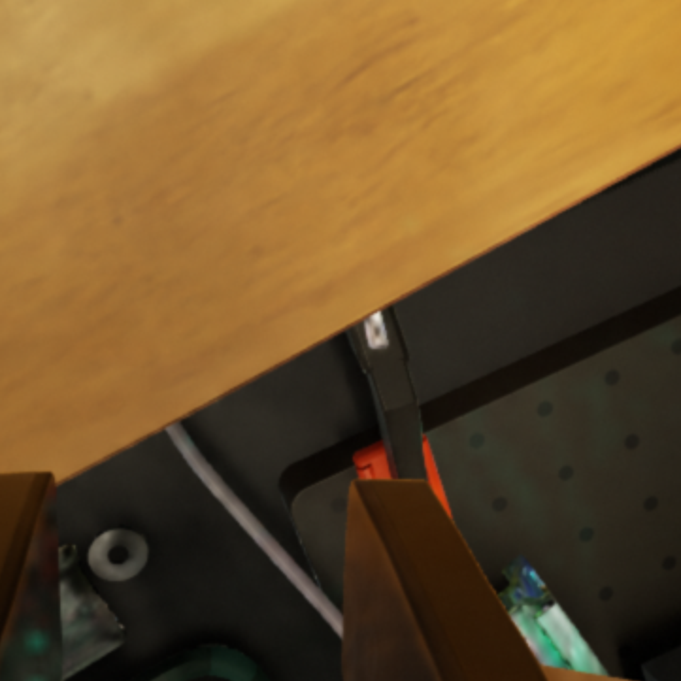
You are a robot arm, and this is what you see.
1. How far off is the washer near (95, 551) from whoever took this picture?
313 mm.
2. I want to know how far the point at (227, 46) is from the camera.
187 mm.
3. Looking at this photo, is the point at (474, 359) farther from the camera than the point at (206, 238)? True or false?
True.
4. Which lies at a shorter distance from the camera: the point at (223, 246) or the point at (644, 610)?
The point at (223, 246).
